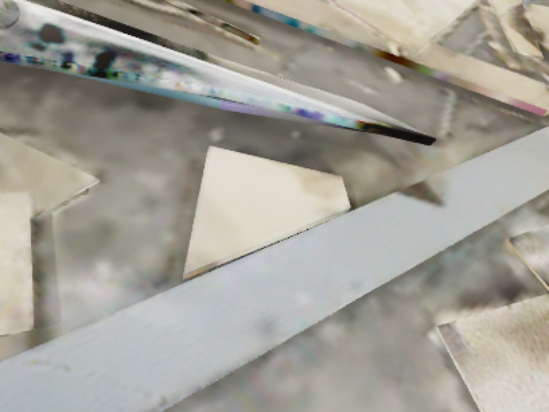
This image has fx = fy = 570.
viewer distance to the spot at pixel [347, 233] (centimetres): 15
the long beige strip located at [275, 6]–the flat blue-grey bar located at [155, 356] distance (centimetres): 13
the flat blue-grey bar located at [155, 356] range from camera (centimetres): 12
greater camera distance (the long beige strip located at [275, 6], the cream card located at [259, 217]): long beige strip
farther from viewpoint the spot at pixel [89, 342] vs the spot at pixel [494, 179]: spot at pixel [494, 179]
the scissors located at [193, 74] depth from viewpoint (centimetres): 16
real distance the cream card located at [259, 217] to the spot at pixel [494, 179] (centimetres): 8
